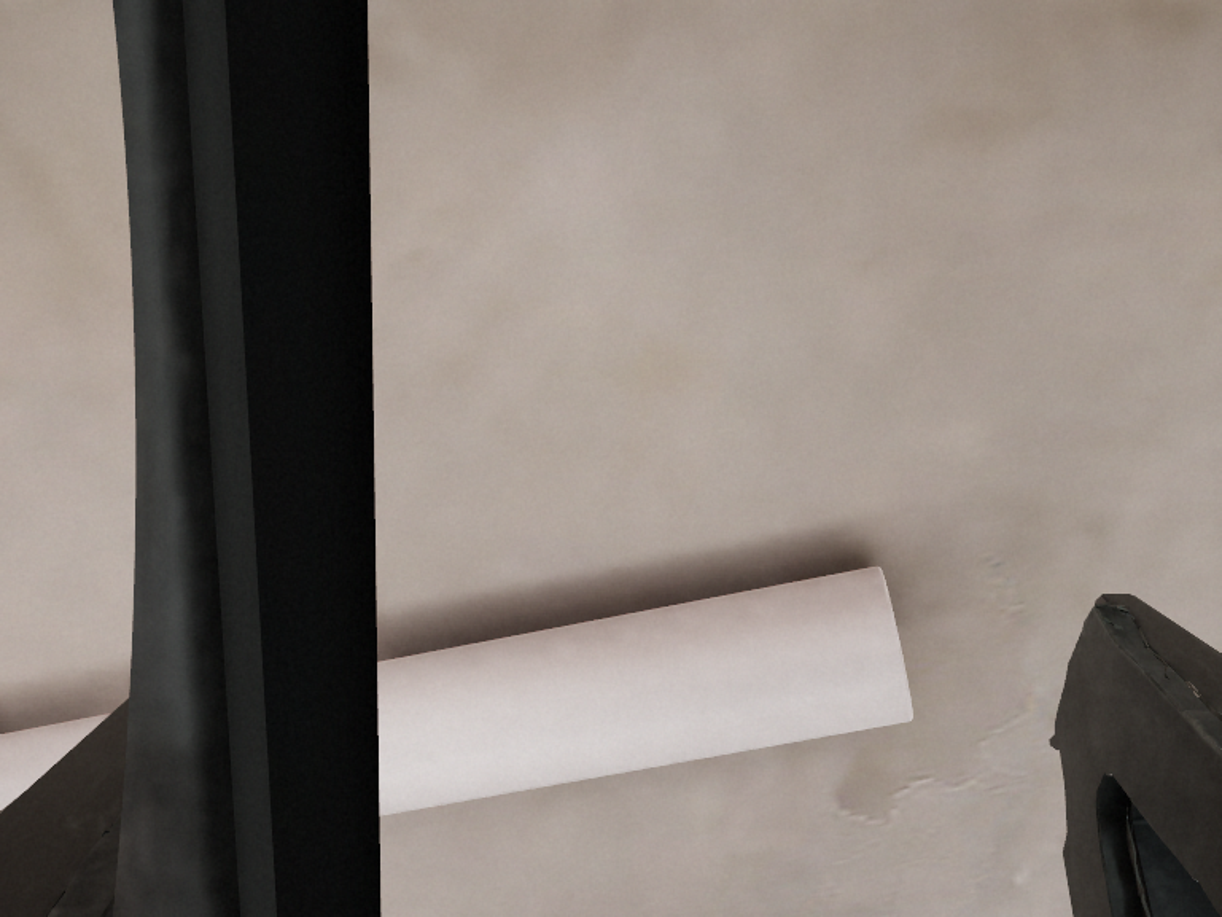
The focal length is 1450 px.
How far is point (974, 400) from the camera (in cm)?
27.4
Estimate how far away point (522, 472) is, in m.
0.281
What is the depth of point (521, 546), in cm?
29.3
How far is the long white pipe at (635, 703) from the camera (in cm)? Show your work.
True span ~ 3.0 cm
Edges: (620, 616), (647, 767)
Span in the image = sqrt((647 - 620)**2 + (767 - 616)**2) = 153 px
Distance = focal length * true span / span in the image = 1450 * 3.0 / 153 = 28.4 cm
